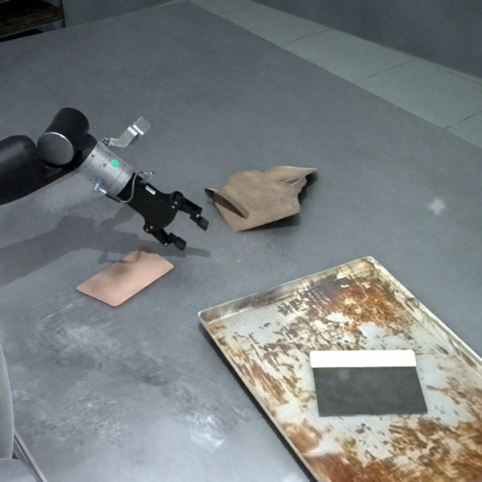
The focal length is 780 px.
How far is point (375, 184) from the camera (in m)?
1.520
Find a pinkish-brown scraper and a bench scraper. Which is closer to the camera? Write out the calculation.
Pinkish-brown scraper: pixel (116, 291), depth ≈ 124.8 cm
Bench scraper: pixel (359, 394), depth ≈ 106.2 cm
Depths: 106.2 < 124.8
Closer to the camera: bench scraper
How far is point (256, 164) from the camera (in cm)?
158.4
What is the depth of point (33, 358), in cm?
112.8
